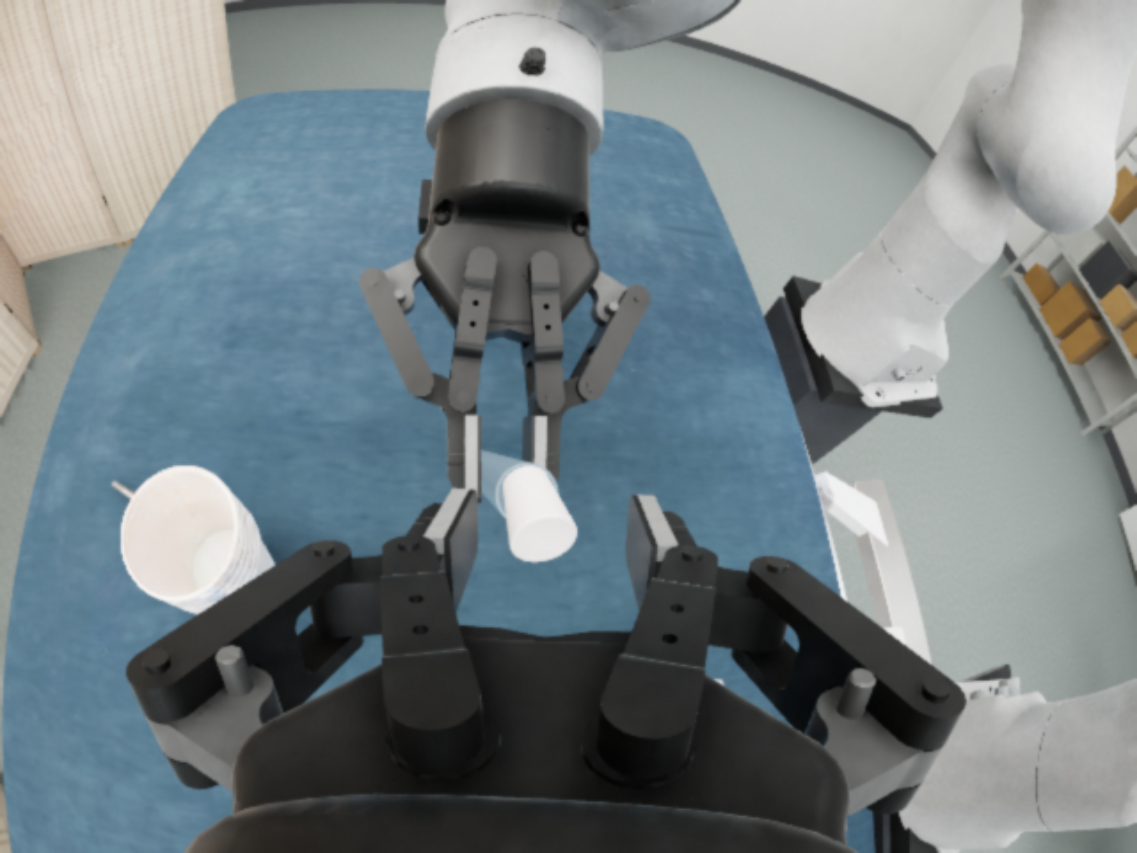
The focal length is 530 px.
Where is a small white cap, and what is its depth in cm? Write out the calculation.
Position in the image: (537, 500)
Endpoints: (508, 475), (555, 557)
Size in pixels = √((555 − 508)² + (557 − 475)²) = 95 px
True size ≈ 3.0 cm
Depth = focal length × true size / size in pixels = 530 × 3.0 / 95 = 16.7 cm
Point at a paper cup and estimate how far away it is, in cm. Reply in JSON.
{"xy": [166, 539], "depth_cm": 25.0}
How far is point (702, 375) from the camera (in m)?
0.514
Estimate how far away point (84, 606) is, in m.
0.271
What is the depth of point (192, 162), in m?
0.509
